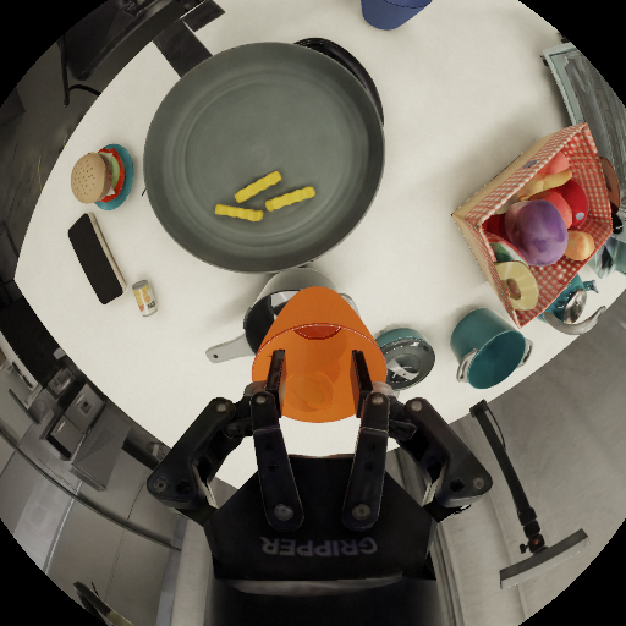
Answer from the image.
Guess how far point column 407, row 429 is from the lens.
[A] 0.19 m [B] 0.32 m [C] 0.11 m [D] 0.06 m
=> [C]
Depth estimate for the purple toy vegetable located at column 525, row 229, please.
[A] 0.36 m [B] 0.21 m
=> [B]
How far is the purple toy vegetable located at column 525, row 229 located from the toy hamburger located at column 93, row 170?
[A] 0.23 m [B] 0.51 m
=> [B]
